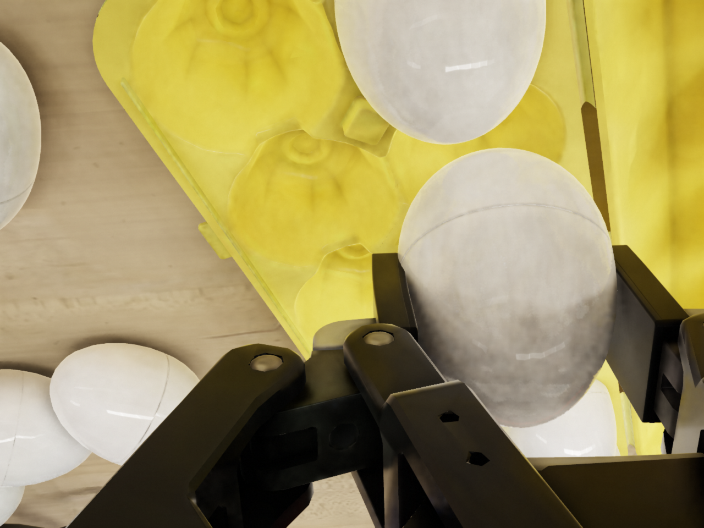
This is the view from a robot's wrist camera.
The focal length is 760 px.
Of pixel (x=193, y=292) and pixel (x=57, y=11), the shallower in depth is pixel (x=57, y=11).
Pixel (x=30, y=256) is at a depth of 26.2cm.
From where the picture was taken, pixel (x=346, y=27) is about 15.6cm away.
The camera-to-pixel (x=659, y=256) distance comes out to 26.8cm.
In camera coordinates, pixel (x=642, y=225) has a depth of 24.2cm.
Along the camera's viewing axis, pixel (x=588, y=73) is 18.5cm out.
